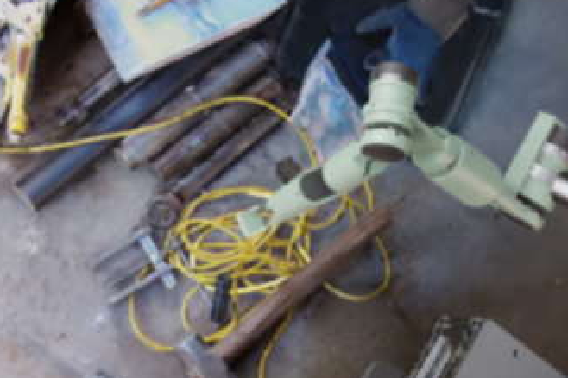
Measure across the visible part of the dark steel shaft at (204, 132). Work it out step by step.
Physical size ≈ 17.9 cm
Edge pixels: (152, 174), (246, 100)
Size in pixels = sqrt((246 - 152)^2 + (174 - 100)^2) = 120 px
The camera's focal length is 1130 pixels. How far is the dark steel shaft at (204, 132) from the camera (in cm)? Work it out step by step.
Depth = focal length * physical size / size in pixels = 1130 * 17.9 / 120 = 168.6 cm
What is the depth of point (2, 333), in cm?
157.1
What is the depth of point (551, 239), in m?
1.927
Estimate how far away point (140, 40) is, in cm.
152.3
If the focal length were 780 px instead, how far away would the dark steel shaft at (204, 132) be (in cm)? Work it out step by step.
Depth = focal length * physical size / size in pixels = 780 * 17.9 / 120 = 116.3 cm
